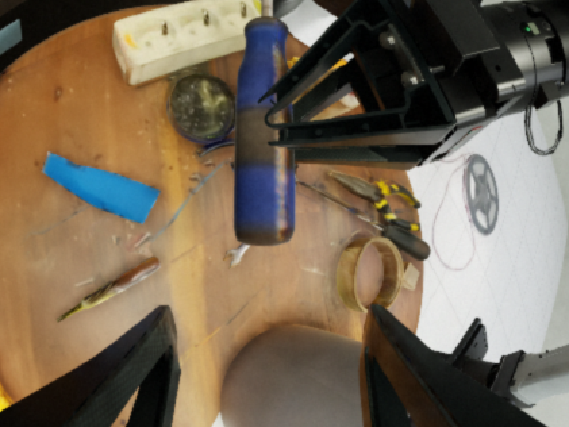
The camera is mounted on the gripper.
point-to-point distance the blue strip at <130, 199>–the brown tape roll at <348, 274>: 23.1 centimetres.
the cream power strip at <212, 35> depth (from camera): 27.9 centimetres.
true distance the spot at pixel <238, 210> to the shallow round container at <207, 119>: 19.3 centimetres.
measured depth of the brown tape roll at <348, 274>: 35.7 centimetres.
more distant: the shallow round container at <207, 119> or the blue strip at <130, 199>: The shallow round container.
